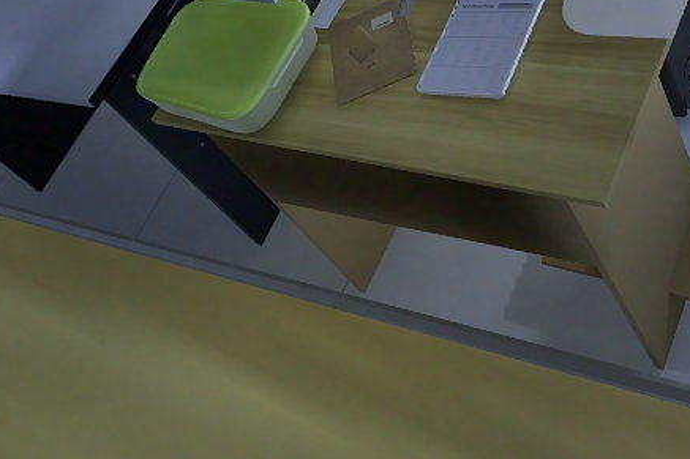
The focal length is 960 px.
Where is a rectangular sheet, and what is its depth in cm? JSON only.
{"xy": [490, 22], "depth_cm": 165.9}
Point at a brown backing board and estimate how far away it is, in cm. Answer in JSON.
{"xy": [375, 41], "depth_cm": 177.5}
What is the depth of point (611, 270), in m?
1.66
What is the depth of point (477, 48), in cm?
163.7
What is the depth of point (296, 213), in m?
2.15
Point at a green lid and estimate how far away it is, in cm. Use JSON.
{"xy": [188, 68], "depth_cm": 187.1}
